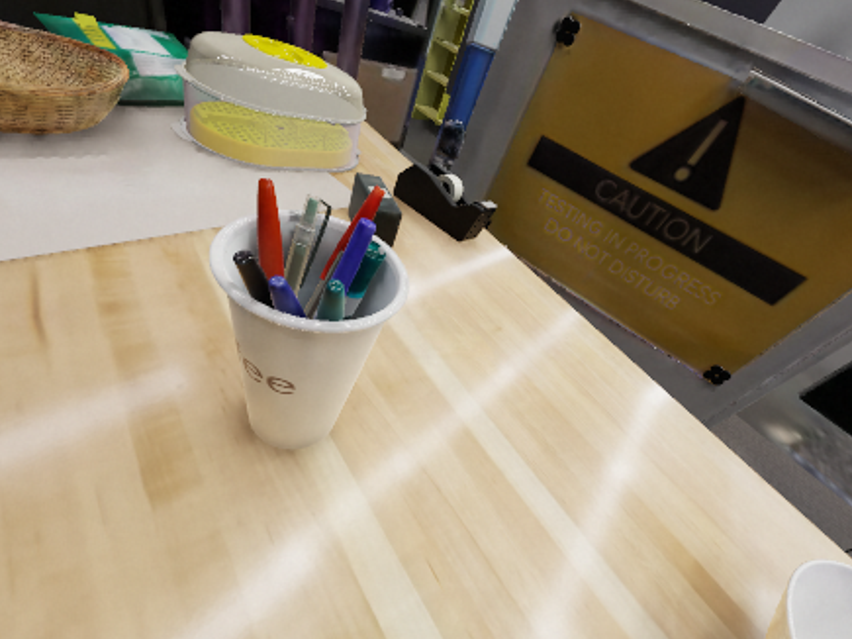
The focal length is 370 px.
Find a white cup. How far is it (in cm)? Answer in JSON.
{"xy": [284, 387], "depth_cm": 18.5}
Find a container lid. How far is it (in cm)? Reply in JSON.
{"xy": [271, 67], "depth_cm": 43.2}
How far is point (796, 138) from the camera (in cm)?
78.3
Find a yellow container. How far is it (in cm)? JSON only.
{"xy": [288, 147], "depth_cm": 48.8}
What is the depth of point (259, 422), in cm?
22.5
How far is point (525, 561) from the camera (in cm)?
24.5
